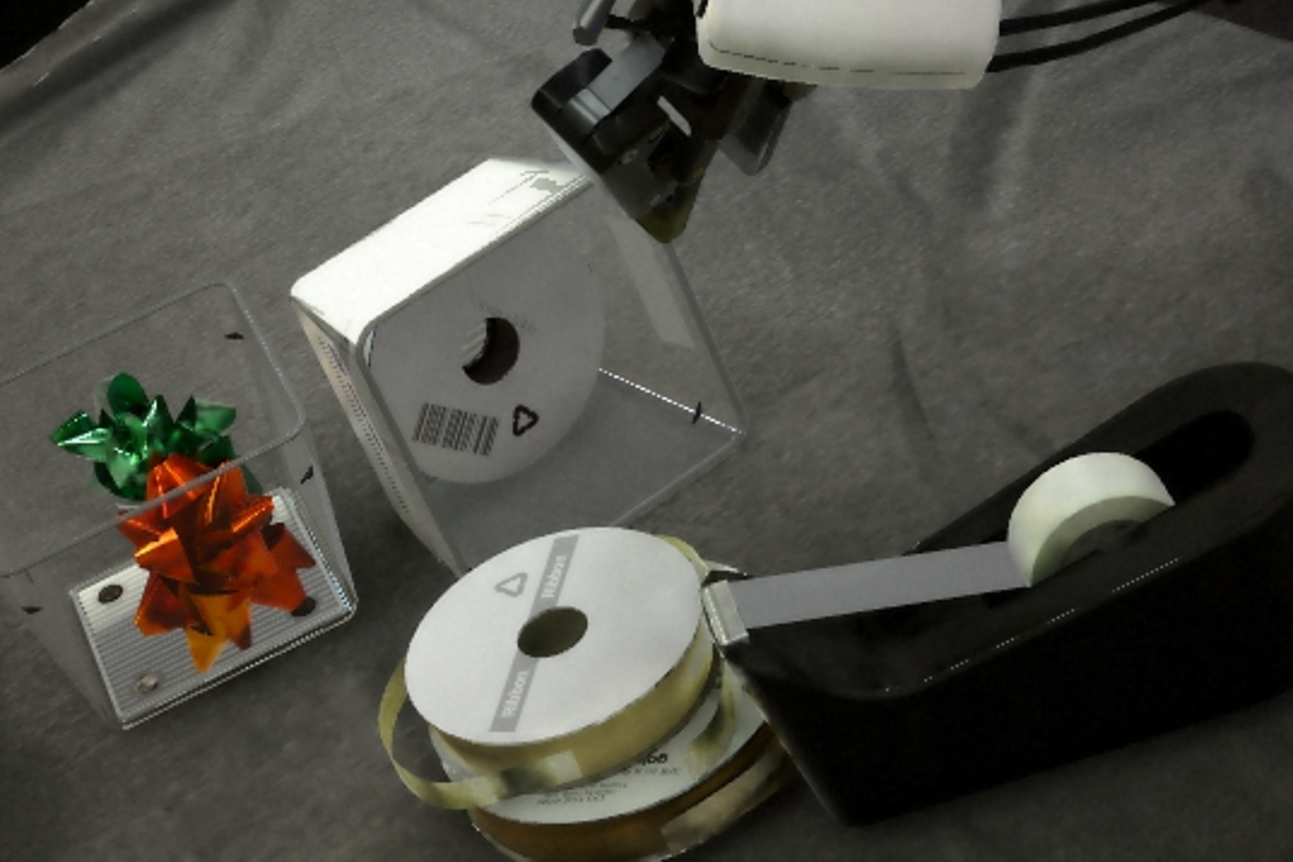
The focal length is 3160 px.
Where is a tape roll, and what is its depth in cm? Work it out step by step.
Position in the image: (1070, 509)
Opposite edges: (1009, 543), (1155, 474)
Size in pixels = √((1155 − 1009)² + (543 − 474)²) = 161 px
Physical size ≈ 4.0 cm
Distance from the camera = focal length × physical size ÷ size in pixels = 3160 × 4.0 ÷ 161 = 78.5 cm
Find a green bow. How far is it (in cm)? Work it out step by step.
Position in the image: (133, 456)
Opposite edges: (129, 498), (159, 395)
Size in pixels = √((159 − 129)² + (498 − 395)²) = 107 px
Physical size ≈ 3.2 cm
Distance from the camera = focal length × physical size ÷ size in pixels = 3160 × 3.2 ÷ 107 = 94.5 cm
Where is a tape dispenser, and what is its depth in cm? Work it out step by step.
Position in the image: (976, 711)
Opposite edges: (1003, 489), (1112, 750)
Size in pixels = √((1112 − 1003)² + (750 − 489)²) = 283 px
Physical size ≈ 7.1 cm
Distance from the camera = focal length × physical size ÷ size in pixels = 3160 × 7.1 ÷ 283 = 79.3 cm
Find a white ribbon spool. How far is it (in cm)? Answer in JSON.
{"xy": [627, 644], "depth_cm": 82.2}
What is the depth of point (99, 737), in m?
0.929
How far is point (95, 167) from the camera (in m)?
1.213
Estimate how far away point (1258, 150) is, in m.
0.979
